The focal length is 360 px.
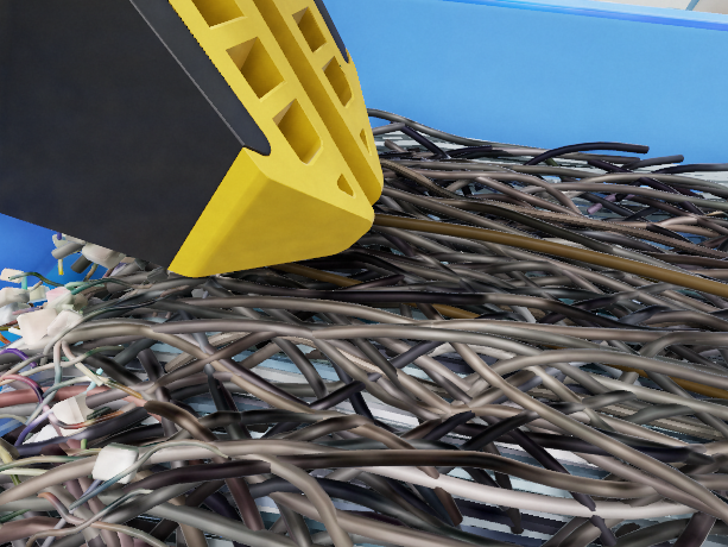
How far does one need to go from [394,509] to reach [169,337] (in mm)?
69

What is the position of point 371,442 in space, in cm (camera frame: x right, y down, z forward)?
(0.3, 4.1, 8.9)

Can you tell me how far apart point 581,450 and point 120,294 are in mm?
133

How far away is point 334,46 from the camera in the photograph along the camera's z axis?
87mm

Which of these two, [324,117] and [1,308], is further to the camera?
[1,308]

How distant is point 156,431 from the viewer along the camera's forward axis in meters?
0.089

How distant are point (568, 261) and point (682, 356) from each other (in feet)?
0.130

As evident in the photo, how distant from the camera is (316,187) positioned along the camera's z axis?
0.065 metres

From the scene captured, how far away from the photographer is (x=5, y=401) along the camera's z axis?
0.091 m

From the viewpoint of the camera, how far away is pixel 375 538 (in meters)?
0.077

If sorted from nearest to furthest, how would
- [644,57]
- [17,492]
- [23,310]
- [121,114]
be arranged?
[121,114]
[17,492]
[23,310]
[644,57]

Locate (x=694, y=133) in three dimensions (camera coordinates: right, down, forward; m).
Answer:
(0.155, -0.065, 0.158)

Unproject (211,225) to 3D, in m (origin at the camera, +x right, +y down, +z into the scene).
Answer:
(-0.025, -0.008, 0.064)

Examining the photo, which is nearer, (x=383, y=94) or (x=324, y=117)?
(x=324, y=117)

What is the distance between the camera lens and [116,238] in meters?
0.071

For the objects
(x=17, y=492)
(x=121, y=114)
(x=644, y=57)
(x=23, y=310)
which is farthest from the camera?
(x=644, y=57)

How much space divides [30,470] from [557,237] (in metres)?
0.148

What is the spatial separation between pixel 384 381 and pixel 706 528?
78 millimetres

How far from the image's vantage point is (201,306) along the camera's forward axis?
0.101 m

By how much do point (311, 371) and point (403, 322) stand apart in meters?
0.027

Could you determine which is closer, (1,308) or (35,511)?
(35,511)

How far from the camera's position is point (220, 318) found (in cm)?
10.0

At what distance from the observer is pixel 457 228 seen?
89 millimetres
